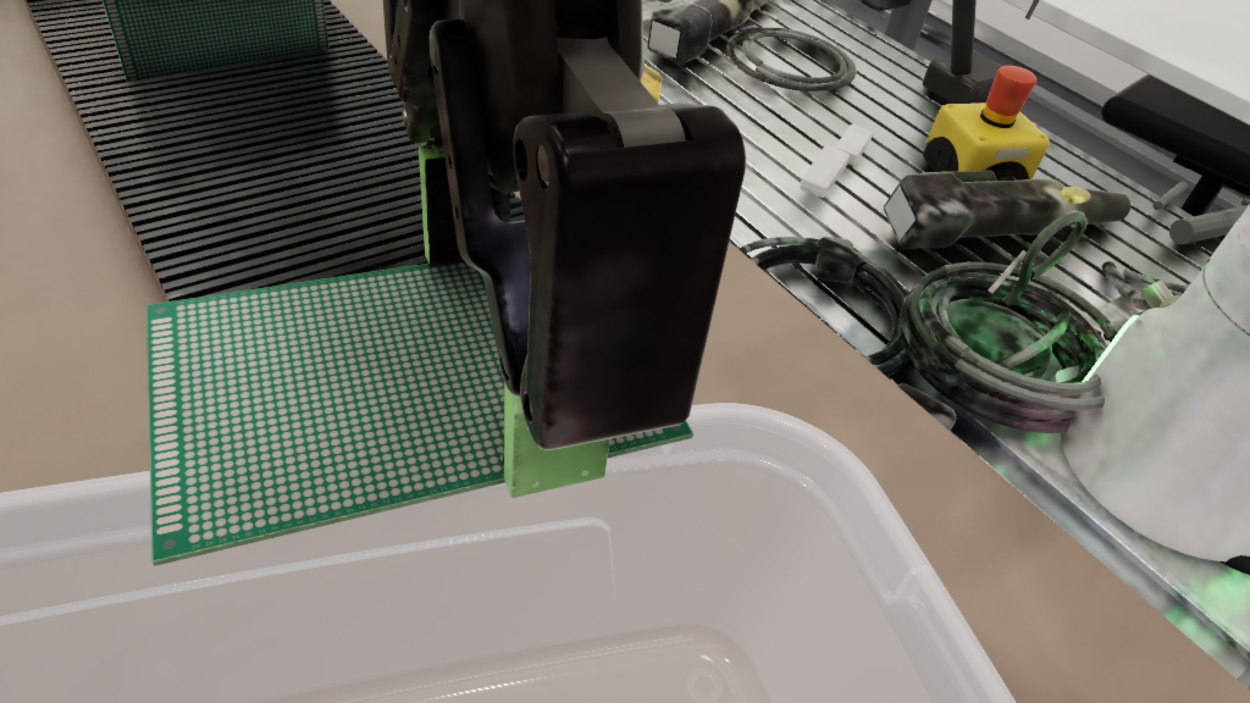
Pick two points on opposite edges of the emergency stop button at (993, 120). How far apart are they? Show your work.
Real size ≈ 8.9 cm
Edge pixels: (937, 113), (1037, 127)
Apparent size = √((1037 - 937)² + (127 - 113)²) = 101 px
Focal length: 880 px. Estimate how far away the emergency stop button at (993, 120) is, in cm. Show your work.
Distance = focal length × real size / apparent size = 880 × 8.9 / 101 = 77.5 cm
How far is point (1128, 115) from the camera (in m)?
1.745
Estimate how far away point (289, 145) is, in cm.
48.3
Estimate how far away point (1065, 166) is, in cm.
88.0
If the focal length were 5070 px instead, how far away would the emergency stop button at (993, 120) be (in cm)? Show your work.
Distance = focal length × real size / apparent size = 5070 × 8.9 / 101 = 446.8 cm
